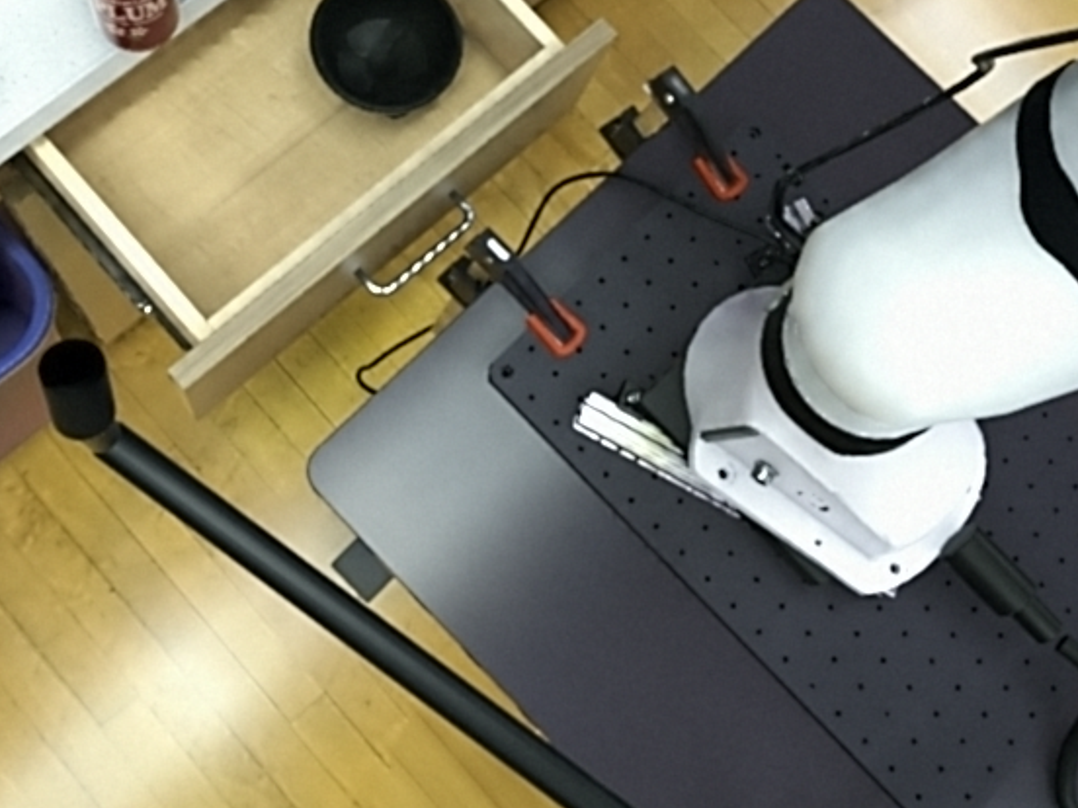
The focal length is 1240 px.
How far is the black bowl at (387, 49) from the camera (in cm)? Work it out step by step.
Physical span ~ 12.3 cm
Edges: (320, 77), (450, 6)
Apparent span = sqrt((450 - 320)**2 + (77 - 6)**2) = 148 px
Distance from the camera = focal length * physical span / apparent span = 1240 * 12.3 / 148 = 103.1 cm
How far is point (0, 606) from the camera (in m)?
1.556
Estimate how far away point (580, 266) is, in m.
0.938
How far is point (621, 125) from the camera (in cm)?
103.1
